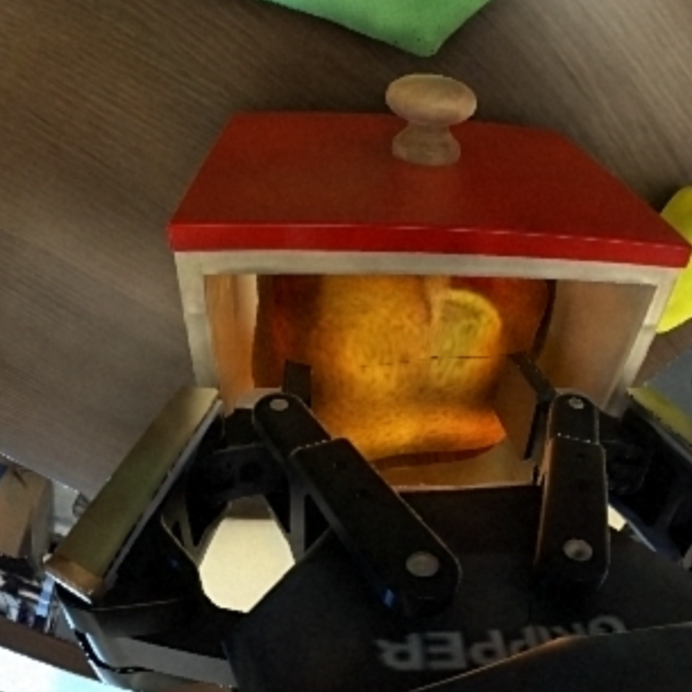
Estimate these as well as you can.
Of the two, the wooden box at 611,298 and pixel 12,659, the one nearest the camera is the wooden box at 611,298.
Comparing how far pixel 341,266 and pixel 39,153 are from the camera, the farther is pixel 39,153.
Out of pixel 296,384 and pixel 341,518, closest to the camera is pixel 341,518.
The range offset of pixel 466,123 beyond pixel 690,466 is 6.5cm.
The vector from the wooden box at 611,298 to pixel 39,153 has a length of 20.6cm.
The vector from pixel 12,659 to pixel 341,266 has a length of 24.2cm.
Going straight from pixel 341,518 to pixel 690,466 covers 8.0cm.
